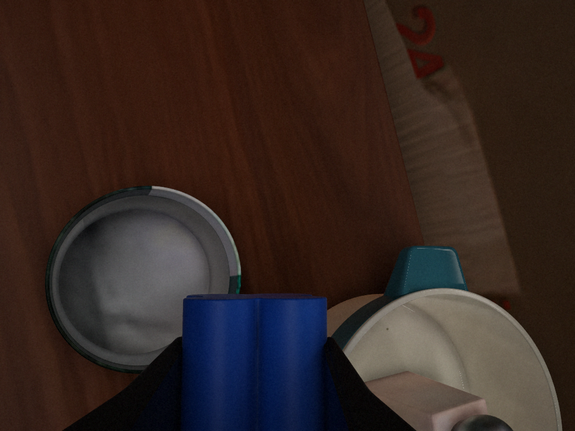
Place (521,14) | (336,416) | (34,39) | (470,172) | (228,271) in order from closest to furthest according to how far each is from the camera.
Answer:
(336,416) < (228,271) < (34,39) < (521,14) < (470,172)

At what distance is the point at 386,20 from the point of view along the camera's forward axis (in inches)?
12.29

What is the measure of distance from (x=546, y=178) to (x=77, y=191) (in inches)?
8.90

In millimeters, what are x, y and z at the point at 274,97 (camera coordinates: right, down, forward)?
(-7, -63, 256)

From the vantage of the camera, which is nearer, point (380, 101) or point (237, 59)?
point (237, 59)

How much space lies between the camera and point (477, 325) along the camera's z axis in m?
0.238

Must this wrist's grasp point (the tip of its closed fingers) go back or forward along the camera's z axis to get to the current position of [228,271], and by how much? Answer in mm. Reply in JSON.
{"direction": "forward", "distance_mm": 64}

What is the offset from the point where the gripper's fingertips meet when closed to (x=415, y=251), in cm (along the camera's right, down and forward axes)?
(6.2, -2.2, 8.1)

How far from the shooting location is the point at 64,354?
0.200 m

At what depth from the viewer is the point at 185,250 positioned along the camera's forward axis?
216 mm

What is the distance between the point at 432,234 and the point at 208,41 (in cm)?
17.9

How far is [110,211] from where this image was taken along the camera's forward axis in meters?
0.197

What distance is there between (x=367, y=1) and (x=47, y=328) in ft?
0.895

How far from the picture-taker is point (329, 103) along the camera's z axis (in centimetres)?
26.9

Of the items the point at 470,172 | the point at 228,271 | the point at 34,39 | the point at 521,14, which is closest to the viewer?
the point at 228,271

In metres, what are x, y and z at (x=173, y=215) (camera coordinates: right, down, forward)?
(-0.049, 0.000, 0.209)

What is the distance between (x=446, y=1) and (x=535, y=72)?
2.74 inches

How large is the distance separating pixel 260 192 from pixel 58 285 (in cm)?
10.2

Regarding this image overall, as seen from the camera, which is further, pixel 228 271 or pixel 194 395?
pixel 228 271

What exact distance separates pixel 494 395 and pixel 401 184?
4.80 inches

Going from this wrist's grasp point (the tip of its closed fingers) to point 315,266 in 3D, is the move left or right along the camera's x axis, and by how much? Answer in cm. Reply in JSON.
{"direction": "right", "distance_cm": 2.2}

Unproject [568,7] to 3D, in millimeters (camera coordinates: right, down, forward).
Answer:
(131, -97, 224)

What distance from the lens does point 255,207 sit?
24.3cm

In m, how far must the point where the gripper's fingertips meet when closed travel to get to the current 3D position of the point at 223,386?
0.016

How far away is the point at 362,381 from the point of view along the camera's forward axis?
3.93 inches

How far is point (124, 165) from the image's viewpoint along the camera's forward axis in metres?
0.221

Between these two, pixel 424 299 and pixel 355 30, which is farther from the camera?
pixel 355 30
